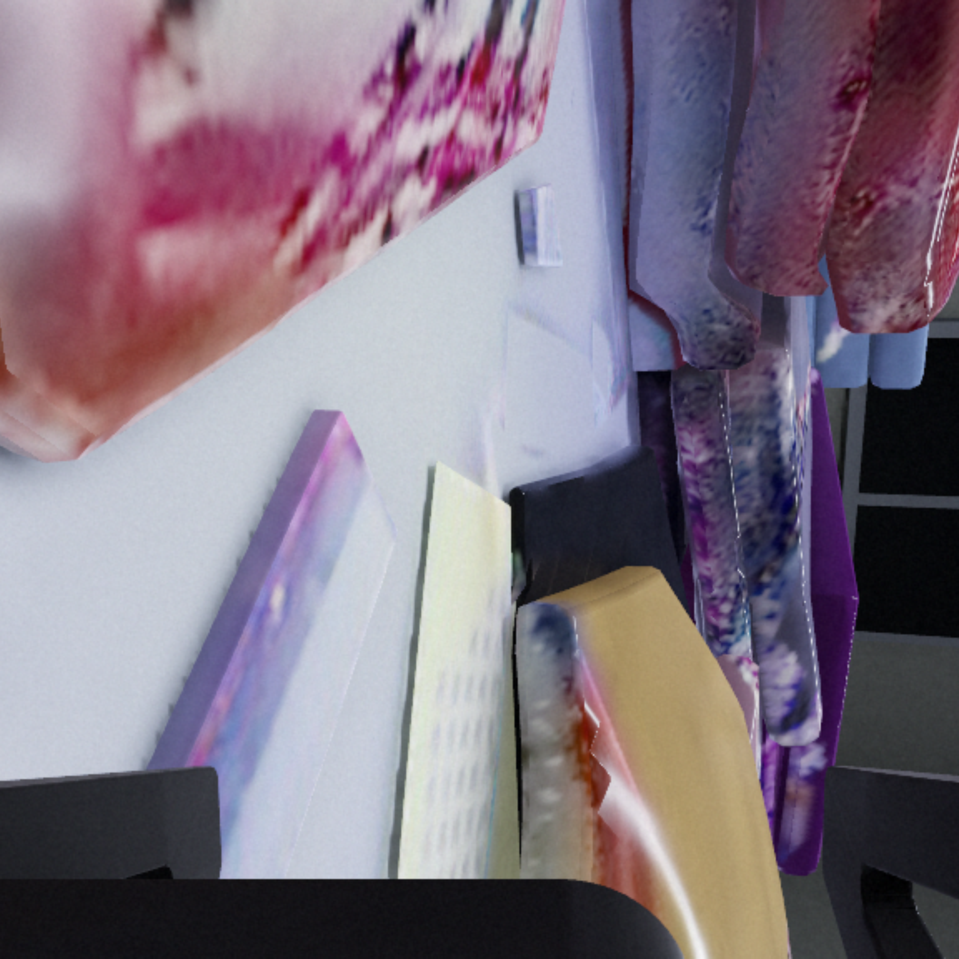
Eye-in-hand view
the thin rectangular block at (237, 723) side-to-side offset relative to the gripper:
left: 5.1 cm
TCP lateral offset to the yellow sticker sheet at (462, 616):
left: 2.5 cm
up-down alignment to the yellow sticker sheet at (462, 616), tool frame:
down: 1.9 cm
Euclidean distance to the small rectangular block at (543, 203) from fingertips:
27.0 cm
